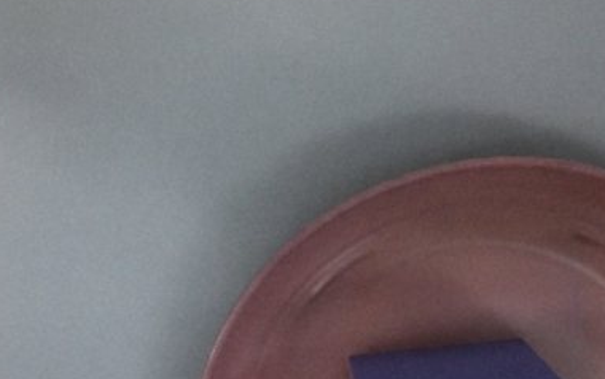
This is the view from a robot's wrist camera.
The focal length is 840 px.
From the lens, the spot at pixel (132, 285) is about 28.7 cm away.
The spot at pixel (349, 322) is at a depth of 28.6 cm.
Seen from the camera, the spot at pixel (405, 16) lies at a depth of 27.6 cm.
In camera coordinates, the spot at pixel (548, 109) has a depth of 28.2 cm.
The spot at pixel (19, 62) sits 27.5 cm from the camera.
